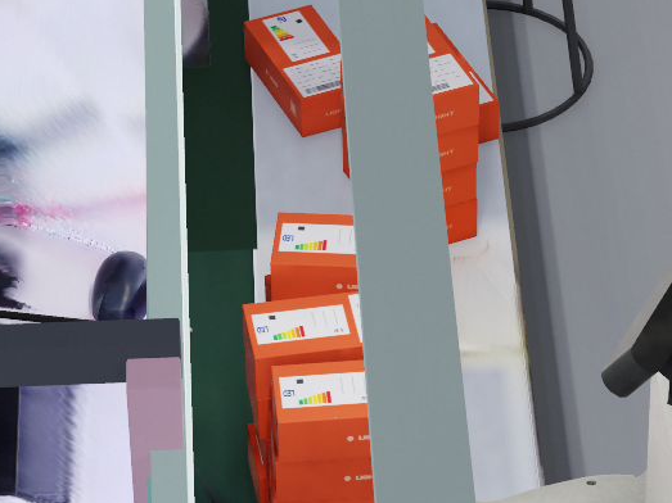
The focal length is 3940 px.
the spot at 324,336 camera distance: 420 cm.
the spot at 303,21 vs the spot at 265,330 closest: The spot at 265,330.
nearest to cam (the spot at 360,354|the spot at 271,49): The spot at 360,354.
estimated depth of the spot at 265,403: 421 cm.
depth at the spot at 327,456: 412 cm.
